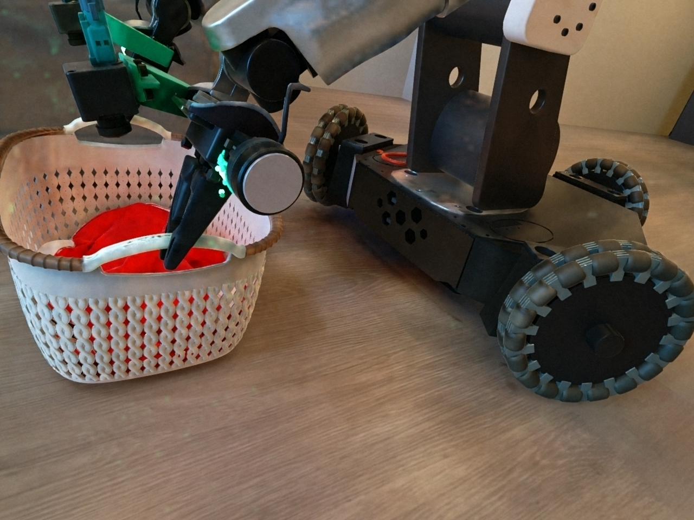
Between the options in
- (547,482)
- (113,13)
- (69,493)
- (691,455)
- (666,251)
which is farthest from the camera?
(666,251)

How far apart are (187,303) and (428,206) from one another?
0.35 meters

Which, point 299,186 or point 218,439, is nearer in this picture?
point 299,186

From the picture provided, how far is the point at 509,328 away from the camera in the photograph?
18.28 inches

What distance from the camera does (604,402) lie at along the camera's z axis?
53.2 centimetres

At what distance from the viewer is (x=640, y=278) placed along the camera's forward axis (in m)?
0.43

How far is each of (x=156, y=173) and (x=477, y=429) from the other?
0.49 meters

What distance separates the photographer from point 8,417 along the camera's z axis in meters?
0.36

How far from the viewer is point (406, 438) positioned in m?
0.42

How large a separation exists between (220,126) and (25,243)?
1.036ft

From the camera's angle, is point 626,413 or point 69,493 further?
point 626,413

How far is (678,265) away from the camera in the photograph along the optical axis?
102.8 cm

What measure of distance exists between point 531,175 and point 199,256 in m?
0.47

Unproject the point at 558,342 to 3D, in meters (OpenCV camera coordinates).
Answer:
(0.229, 0.090, 0.474)

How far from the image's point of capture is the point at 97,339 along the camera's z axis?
35.2cm

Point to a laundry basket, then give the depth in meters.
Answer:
(72,274), 0.313 meters

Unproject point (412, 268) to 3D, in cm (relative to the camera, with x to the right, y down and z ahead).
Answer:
(11.2, 1.5, 74.1)

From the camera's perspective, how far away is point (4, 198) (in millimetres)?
388
